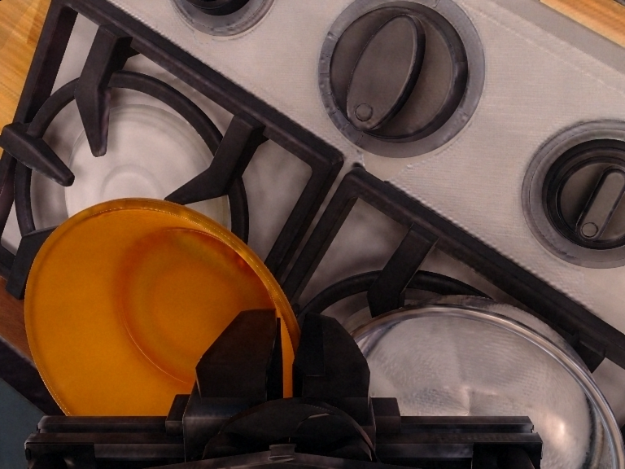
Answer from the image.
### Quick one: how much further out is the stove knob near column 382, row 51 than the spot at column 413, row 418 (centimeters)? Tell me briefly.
I'd say 8.0 cm.

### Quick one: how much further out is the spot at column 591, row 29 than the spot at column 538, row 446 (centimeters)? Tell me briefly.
I'd say 9.1 cm.

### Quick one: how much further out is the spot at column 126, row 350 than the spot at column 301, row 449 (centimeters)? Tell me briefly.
I'd say 8.7 cm.

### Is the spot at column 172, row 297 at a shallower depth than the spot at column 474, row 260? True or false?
True.

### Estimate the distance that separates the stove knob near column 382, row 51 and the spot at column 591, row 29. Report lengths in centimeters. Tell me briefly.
About 6.8 cm, straight-line.

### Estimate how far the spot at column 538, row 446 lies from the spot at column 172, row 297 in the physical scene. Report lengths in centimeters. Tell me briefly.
Somewhere around 11.1 cm.

